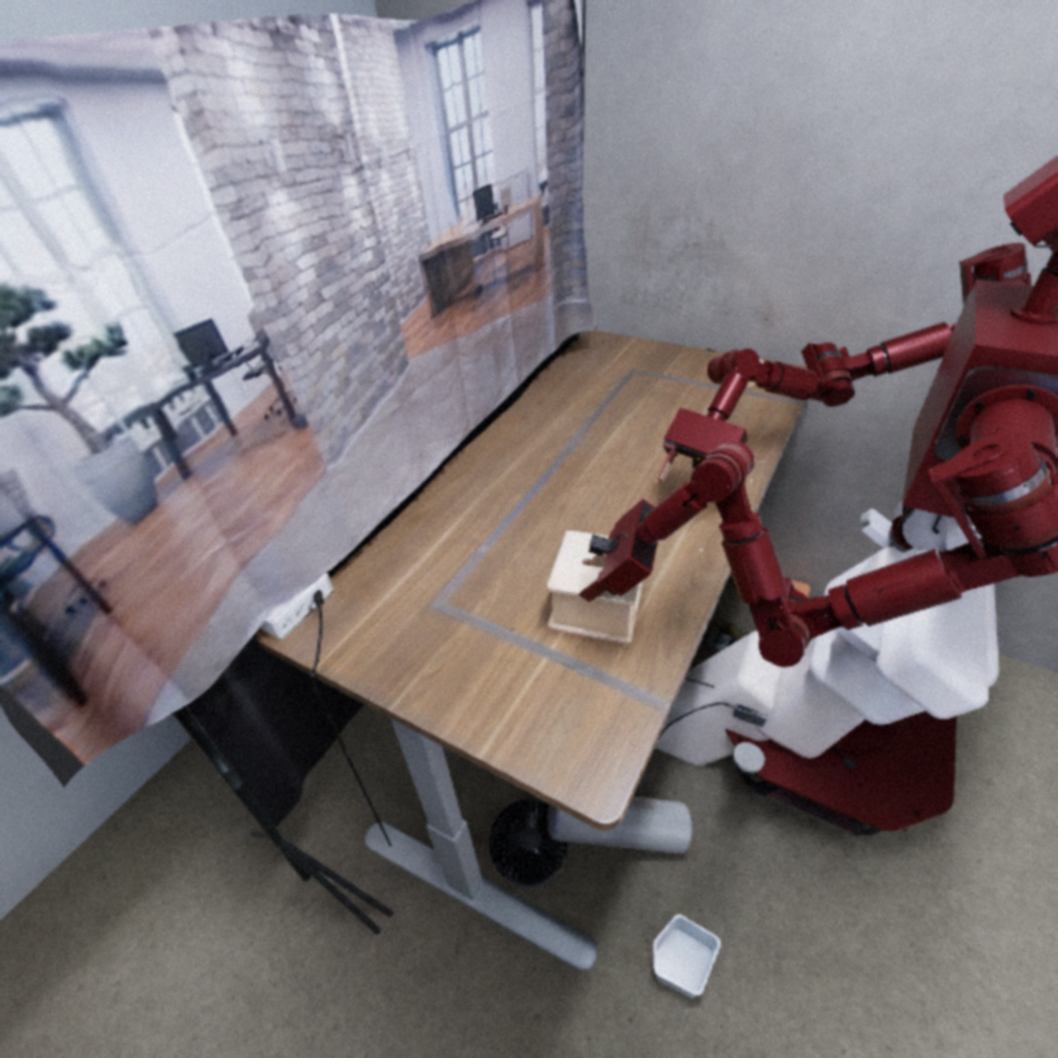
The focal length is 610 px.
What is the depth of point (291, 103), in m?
0.86
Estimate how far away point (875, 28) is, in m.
1.31
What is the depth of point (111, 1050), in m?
1.37
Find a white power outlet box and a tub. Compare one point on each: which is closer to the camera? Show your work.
White power outlet box: at (291, 610), depth ≈ 111.5 cm
Tub: at (680, 966), depth ≈ 143.1 cm
Compare the depths: 111.5 < 143.1
Answer: white power outlet box
